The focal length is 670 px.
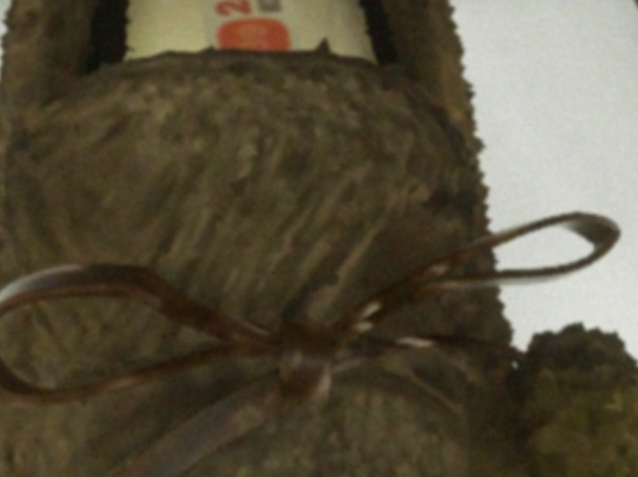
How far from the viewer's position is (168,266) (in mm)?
71

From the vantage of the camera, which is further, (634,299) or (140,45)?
(634,299)

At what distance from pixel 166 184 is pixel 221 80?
1.2 centimetres

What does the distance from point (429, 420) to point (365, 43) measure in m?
0.083

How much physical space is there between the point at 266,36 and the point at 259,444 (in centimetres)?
8.8

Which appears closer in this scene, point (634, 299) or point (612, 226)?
point (612, 226)

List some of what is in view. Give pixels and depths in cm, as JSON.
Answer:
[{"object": "brown plush slipper", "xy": [305, 124], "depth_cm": 7.0}]

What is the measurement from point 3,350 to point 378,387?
50 millimetres

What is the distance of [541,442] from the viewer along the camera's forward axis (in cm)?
7.5

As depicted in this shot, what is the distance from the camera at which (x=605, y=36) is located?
0.198 meters

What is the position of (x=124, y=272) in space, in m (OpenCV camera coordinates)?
(-0.018, 0.003, 0.061)

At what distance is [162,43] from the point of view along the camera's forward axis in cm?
13.1

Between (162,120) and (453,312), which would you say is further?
(453,312)

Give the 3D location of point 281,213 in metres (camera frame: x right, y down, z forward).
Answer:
(-0.004, -0.003, 0.071)

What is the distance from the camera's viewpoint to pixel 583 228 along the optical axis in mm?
86

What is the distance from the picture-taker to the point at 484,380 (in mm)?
96

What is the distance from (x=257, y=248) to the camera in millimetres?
72

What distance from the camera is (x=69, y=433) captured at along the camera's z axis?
7.7 centimetres
